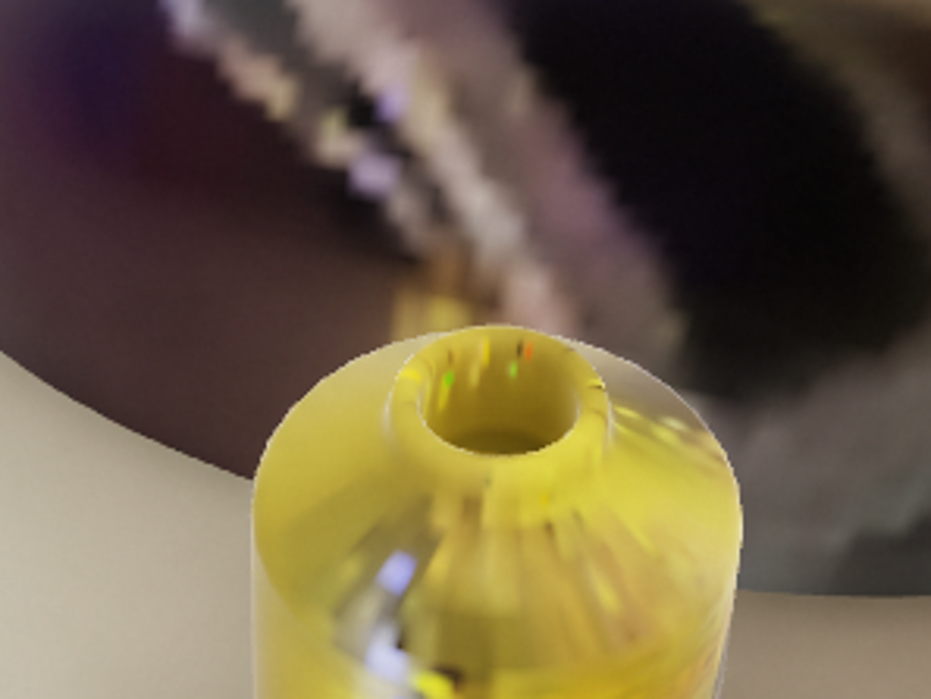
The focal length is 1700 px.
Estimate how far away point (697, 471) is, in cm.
21.8
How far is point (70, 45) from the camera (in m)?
0.34
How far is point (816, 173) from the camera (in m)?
0.29
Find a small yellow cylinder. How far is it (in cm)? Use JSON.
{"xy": [440, 656], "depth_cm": 20.3}
